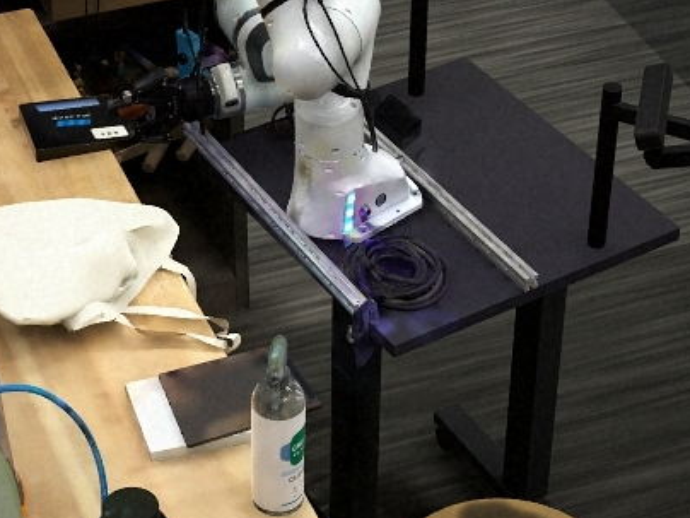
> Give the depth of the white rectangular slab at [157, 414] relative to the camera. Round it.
300 centimetres
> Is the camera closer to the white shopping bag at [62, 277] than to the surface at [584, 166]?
yes
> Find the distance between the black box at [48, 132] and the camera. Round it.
354 centimetres
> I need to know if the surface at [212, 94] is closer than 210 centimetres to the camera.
no
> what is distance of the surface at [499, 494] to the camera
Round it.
429 centimetres
